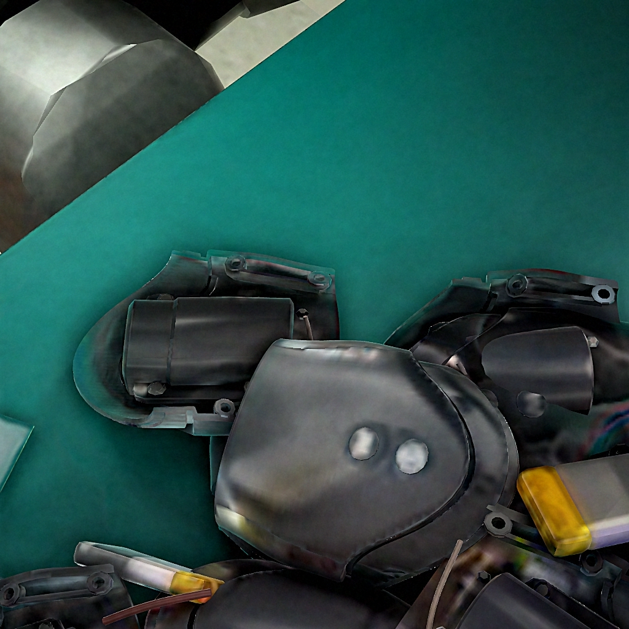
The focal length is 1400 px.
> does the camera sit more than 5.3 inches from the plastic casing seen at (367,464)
yes
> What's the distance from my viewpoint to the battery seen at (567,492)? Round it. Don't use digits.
eleven inches
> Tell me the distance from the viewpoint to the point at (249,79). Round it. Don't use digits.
fifteen inches
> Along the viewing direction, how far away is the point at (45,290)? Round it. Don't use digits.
fourteen inches
